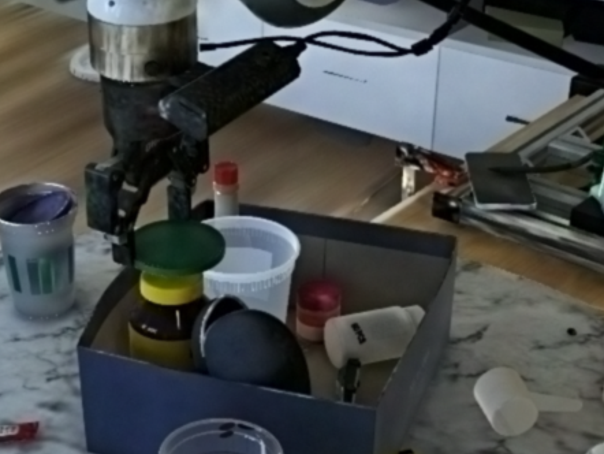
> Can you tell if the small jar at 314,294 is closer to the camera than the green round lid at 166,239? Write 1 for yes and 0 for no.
0
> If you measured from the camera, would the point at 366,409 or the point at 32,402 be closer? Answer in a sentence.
The nearer one is the point at 366,409.
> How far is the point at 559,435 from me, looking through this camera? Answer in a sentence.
I'd estimate 1191mm.
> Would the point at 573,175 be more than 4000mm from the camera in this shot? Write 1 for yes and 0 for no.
0
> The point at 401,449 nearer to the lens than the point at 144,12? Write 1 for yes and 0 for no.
0
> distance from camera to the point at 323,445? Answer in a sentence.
I'd estimate 1050mm.
